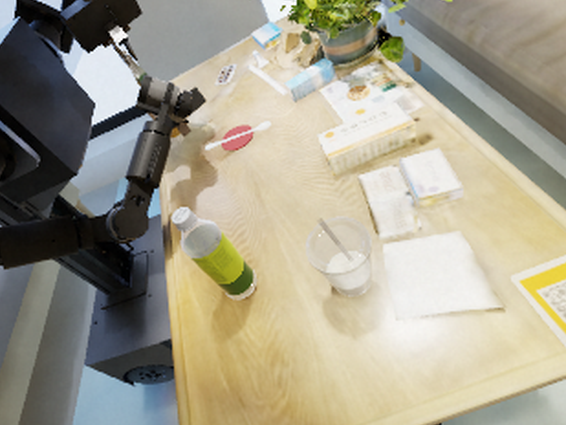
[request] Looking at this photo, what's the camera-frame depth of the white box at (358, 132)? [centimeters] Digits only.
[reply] 72.4
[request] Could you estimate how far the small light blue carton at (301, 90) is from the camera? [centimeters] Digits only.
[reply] 91.9
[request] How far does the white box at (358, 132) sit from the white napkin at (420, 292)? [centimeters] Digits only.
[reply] 31.2
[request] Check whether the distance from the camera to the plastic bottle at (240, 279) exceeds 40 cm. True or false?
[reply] True
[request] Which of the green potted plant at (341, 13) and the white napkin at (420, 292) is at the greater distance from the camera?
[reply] green potted plant
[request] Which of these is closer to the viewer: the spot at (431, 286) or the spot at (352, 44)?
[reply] spot at (431, 286)
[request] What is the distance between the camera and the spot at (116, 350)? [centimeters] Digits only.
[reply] 113.6
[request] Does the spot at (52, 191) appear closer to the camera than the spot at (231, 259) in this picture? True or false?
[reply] False
